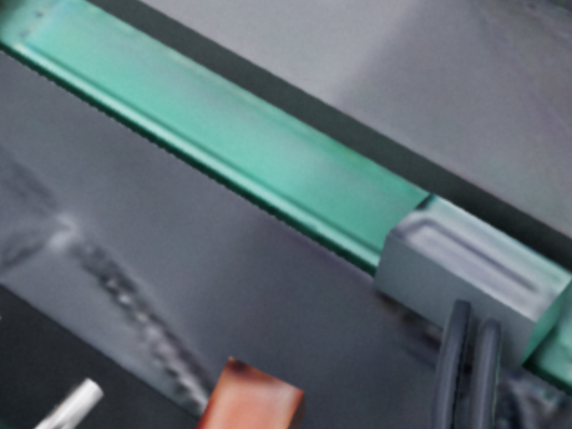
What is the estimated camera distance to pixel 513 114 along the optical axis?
23.7 centimetres

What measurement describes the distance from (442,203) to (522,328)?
0.087 ft

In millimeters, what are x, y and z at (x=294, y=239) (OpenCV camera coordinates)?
(1, 4, 229)

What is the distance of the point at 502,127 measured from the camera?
23.5 cm

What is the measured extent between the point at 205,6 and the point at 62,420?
0.082 m

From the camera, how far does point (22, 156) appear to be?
0.783ft

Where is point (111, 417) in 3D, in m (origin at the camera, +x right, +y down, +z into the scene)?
(-0.030, 0.035, 0.236)

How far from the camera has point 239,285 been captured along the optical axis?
22.3cm

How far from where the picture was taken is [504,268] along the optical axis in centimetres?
21.2

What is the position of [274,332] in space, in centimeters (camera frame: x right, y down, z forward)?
(-0.2, 1.9, 21.8)

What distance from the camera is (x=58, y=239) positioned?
22.9 centimetres

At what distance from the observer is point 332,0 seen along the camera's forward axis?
252 mm

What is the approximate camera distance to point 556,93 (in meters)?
0.240

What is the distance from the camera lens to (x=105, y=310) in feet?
0.724
